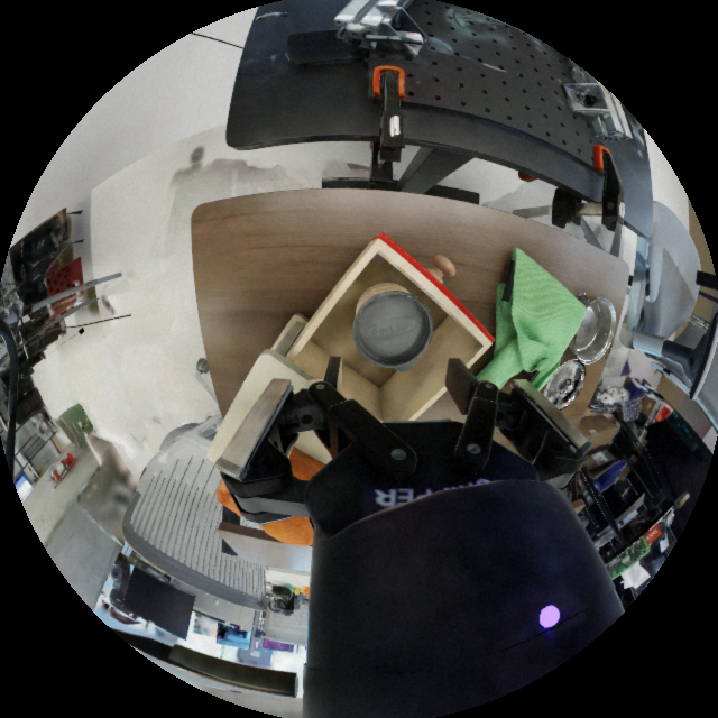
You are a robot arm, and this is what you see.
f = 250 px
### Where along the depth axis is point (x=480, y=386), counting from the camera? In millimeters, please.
roughly 119 millimetres

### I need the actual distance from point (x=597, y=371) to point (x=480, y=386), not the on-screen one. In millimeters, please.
roughly 390 millimetres

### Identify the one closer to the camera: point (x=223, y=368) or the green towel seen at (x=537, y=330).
the green towel seen at (x=537, y=330)

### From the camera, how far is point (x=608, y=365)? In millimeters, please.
roughly 1068 millimetres

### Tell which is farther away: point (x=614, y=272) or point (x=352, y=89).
point (x=614, y=272)

